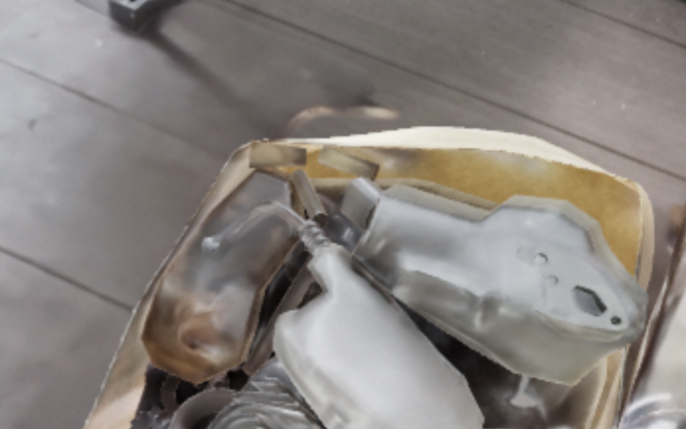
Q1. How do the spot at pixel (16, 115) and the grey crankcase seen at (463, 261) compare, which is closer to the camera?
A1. the grey crankcase seen at (463, 261)

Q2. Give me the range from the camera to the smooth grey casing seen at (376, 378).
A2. ~56.9 cm

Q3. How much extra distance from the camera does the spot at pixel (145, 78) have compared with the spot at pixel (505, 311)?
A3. ~29.0 cm

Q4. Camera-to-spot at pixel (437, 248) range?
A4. ~65.7 cm

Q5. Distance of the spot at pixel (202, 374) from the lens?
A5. ~65.5 cm

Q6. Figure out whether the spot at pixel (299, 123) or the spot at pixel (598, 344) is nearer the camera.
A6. the spot at pixel (598, 344)

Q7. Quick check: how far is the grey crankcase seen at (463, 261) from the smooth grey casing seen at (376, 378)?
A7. ~11.6 cm

